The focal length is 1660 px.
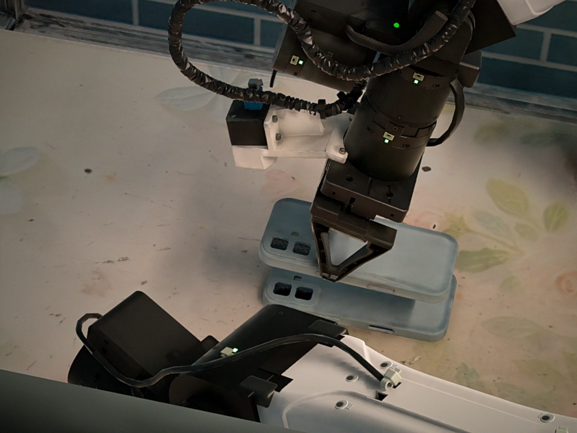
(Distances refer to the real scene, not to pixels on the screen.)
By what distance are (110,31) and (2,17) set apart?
107 millimetres

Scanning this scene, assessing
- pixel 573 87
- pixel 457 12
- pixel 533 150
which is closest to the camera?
pixel 457 12

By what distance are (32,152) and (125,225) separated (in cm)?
12.5

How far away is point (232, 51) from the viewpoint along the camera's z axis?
5.208 ft

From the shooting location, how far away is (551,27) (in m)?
1.540

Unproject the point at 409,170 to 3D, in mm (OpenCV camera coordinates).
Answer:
(89, -34, 1216)

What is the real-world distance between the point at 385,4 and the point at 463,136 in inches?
14.41

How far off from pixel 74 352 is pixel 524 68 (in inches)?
21.50

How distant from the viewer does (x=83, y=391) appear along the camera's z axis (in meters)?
0.076

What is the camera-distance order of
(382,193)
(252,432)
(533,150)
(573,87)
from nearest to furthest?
(252,432) < (382,193) < (533,150) < (573,87)

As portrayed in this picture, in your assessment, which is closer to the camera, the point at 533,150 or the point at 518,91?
the point at 533,150

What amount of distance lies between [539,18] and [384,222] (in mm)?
328

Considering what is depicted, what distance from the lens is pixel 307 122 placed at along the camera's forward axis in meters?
1.225

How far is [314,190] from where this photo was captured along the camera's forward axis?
1.436m

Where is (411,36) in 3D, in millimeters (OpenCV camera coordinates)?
(84, -122, 1133)

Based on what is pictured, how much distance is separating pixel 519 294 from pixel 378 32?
0.322 metres

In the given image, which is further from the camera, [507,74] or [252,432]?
[507,74]

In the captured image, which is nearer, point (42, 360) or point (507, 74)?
point (42, 360)

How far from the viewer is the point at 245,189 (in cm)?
143.4

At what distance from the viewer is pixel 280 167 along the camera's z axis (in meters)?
1.456

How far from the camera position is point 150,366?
869 millimetres

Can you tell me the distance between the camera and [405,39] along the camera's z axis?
3.706ft

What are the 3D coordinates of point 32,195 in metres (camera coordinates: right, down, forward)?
(-0.218, -0.018, 1.417)
